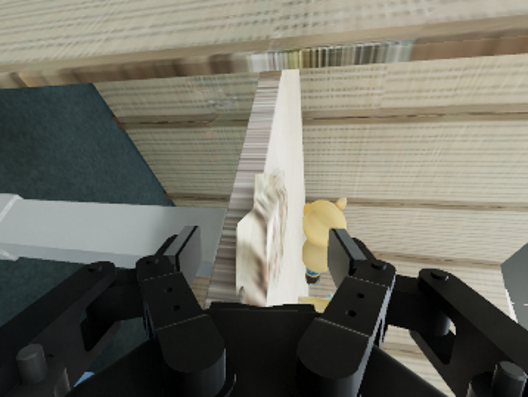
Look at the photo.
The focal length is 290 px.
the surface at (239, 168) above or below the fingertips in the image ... above
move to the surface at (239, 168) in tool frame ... 2.2 cm to the left, 2.1 cm up, 11.0 cm forward
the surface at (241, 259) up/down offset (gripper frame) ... 2.5 cm down
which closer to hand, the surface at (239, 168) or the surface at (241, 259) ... the surface at (241, 259)
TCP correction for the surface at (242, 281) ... 1.4 cm to the left, 4.1 cm down
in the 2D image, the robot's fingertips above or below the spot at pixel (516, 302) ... above
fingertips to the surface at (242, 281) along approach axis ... 3.1 cm
